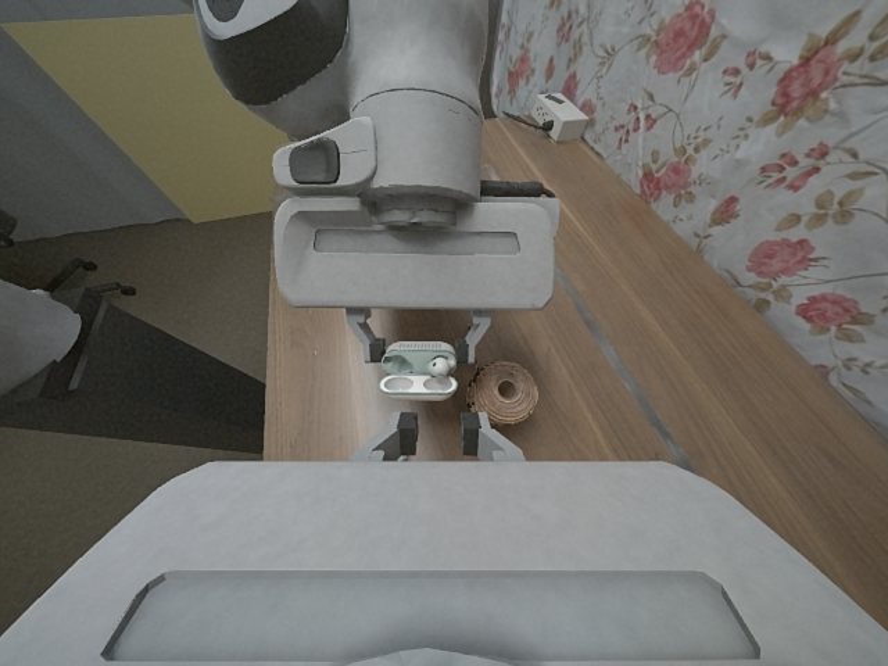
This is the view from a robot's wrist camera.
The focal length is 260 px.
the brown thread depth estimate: 28.6 cm
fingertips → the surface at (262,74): 22.6 cm
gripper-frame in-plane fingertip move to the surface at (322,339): left: 17.2 cm, down: 2.4 cm
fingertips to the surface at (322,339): 28.1 cm
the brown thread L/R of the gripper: right
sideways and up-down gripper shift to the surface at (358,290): left: 5.9 cm, up: 7.0 cm
